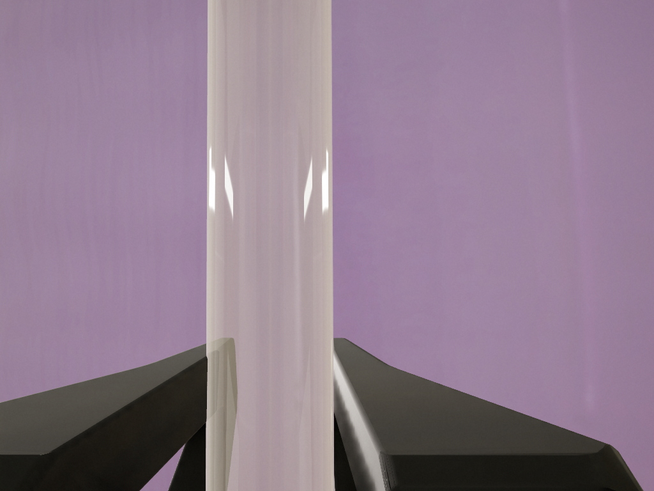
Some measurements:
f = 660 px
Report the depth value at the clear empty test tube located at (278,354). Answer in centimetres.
9.2 centimetres
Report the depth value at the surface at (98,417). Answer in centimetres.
6.1 centimetres
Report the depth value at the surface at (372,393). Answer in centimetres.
7.1 centimetres
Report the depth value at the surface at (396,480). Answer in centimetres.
4.6 centimetres
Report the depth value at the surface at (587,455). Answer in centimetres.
4.9 centimetres
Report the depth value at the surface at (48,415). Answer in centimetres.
6.1 centimetres
